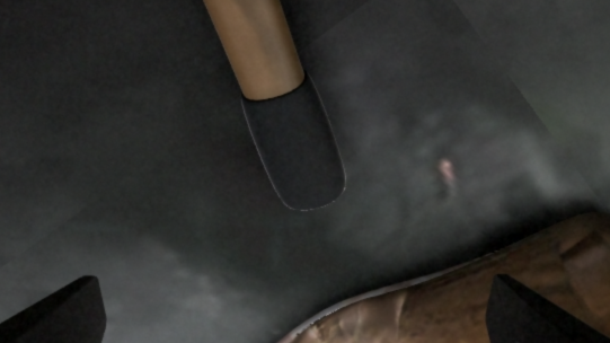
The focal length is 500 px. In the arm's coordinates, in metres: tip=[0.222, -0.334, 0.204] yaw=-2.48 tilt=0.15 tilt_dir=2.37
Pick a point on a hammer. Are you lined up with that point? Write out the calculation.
Hammer: pixel (282, 84)
Going straight down, the gripper lands at: (300, 77)
Error right in the picture ≈ -0.008 m
Error up in the picture ≈ 0.000 m
Picture right, in the arm's axes = (cos(yaw), sin(yaw)) = (cos(-2.48), sin(-2.48)) = (-0.789, -0.614)
Picture up, in the arm's axes = (-sin(yaw), cos(yaw)) = (0.614, -0.789)
Move = error right · picture right + error up · picture up = -0.008 · (-0.789, -0.614) + 0.000 · (0.614, -0.789) = (0.006, 0.005) m
New position = tip + move = (0.222, -0.334) + (0.006, 0.005) = (0.228, -0.329) m
Length of the move = √(0.006² + 0.005²) = 0.008 m
Lined up (within 0.02 m)? 0.008 < 0.02, so yes
